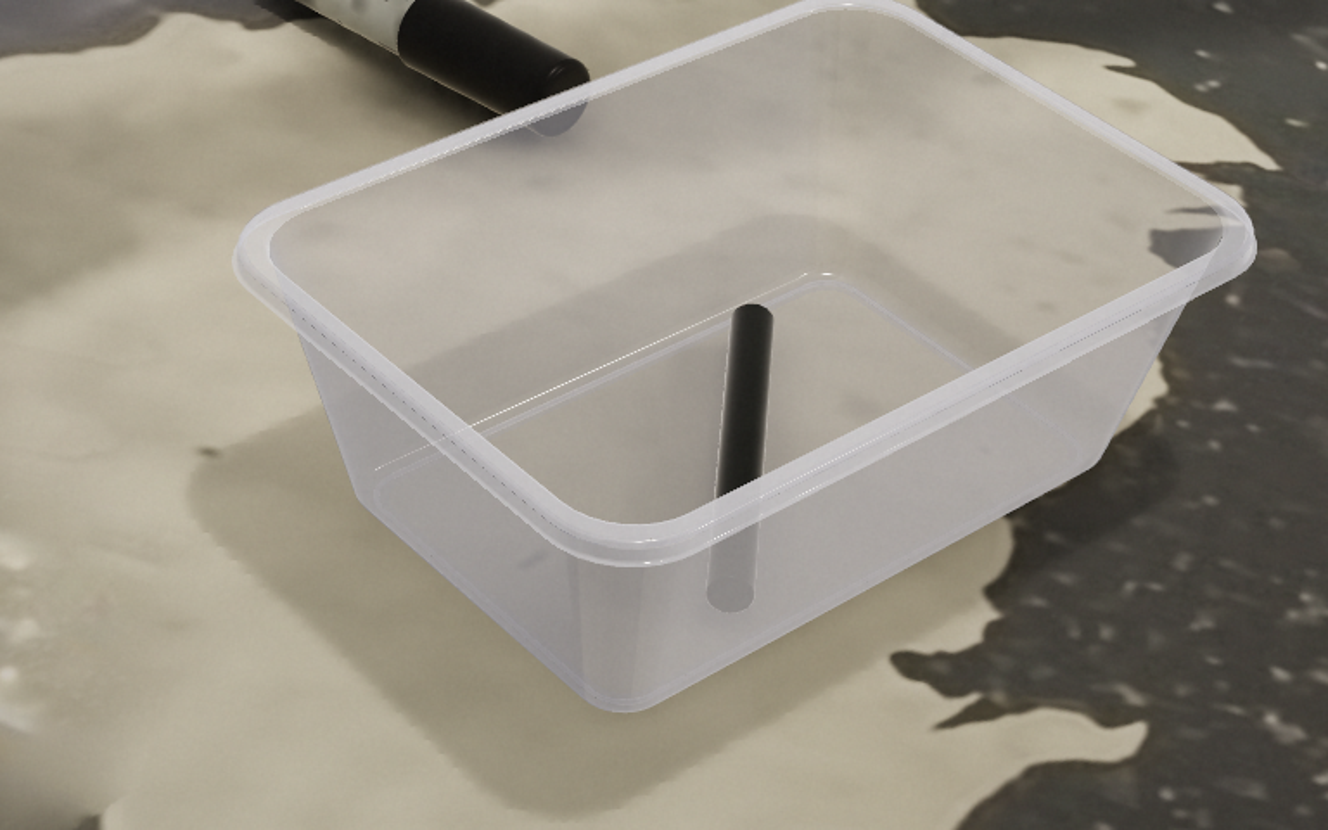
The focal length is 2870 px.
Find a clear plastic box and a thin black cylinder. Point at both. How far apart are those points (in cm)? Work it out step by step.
Clear plastic box: at (472, 362), depth ≈ 55.6 cm
Thin black cylinder: at (742, 452), depth ≈ 54.3 cm
Gap across the image ≈ 5.5 cm
Depth gap = 55.6 − 54.3 = 1.3 cm
Total distance = √(gap across the image² + depth gap²) = √(5.5² + 1.3²) = 5.7 cm
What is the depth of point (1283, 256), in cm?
62.6
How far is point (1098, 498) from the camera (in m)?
0.555
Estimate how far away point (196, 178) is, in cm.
62.8
